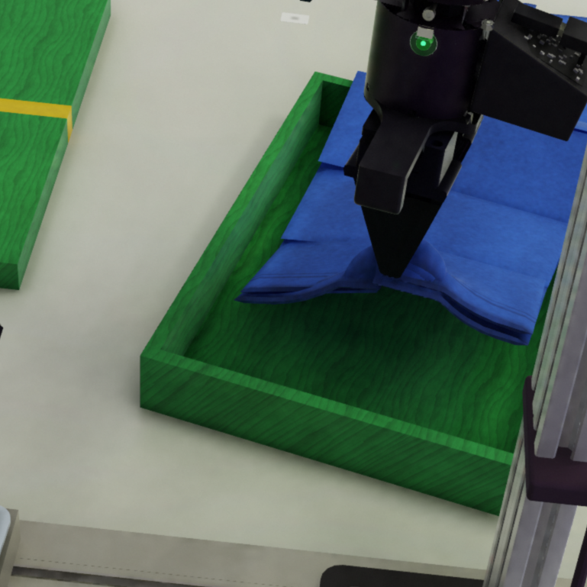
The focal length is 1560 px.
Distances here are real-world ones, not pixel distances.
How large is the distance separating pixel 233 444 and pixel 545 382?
0.981 feet

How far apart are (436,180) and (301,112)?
0.28 metres

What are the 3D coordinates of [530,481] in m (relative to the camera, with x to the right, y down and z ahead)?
(0.083, 0.066, 0.545)

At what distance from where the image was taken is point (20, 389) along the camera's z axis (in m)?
0.84

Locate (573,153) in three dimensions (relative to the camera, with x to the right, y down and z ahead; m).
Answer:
(0.172, -0.086, 0.951)

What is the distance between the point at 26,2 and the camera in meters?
1.08

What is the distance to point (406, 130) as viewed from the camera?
699mm

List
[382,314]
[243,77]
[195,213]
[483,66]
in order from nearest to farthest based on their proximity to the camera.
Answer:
[483,66] → [382,314] → [195,213] → [243,77]

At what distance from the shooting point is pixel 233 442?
0.82 meters

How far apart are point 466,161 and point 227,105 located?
7.24 inches

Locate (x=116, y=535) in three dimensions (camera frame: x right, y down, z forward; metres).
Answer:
(-0.084, 0.115, 0.741)

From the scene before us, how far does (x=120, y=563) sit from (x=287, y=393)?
125mm

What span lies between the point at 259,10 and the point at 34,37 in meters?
0.17

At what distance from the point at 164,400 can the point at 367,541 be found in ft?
0.43

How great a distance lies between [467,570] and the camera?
29.11 inches

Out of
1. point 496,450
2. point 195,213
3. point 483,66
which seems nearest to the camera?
point 483,66

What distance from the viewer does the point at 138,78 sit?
1058 mm

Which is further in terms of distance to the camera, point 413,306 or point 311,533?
point 413,306

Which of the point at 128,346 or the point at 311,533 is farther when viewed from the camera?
the point at 128,346

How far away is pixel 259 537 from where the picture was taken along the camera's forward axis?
772mm

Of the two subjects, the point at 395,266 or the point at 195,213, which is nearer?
the point at 395,266

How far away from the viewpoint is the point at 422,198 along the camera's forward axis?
73.4cm

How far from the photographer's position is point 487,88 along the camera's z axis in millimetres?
699
